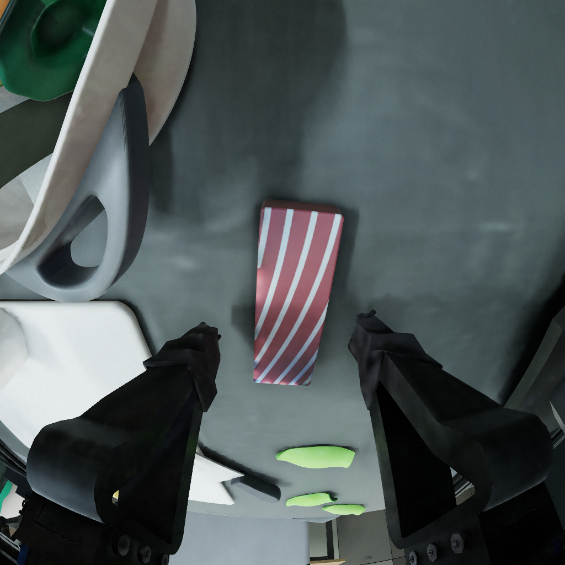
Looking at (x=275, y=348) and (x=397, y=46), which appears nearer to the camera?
(x=397, y=46)

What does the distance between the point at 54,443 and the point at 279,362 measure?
0.284ft

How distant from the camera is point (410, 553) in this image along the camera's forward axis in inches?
1.61

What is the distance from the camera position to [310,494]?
0.225m

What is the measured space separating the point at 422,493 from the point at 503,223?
0.348 feet

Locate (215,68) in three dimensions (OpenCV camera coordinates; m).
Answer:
(-0.021, -0.067, 0.068)

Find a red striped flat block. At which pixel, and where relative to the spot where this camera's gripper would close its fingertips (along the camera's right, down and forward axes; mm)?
(300,250), offset (5, -29, -18)

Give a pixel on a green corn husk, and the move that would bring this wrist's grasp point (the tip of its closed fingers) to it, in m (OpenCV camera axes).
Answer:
(324, 498), offset (0.041, 0.199, 0.117)

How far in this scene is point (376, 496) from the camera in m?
0.245

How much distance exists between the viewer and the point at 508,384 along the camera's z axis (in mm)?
145

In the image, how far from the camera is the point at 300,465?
0.561 ft

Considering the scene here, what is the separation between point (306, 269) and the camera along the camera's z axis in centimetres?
8.9

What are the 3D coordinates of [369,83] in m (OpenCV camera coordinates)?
(0.028, -0.063, 0.070)

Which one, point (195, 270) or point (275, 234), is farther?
point (195, 270)

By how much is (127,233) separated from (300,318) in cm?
6.7

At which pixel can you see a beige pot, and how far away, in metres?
(100, 123), 0.033 metres

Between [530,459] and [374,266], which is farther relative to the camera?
[374,266]

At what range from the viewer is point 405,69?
66 mm

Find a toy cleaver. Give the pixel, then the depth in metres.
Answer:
[255,485], 0.188 metres

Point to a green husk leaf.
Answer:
(342, 510)

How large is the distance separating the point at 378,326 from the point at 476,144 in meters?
0.077

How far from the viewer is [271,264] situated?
0.088 meters
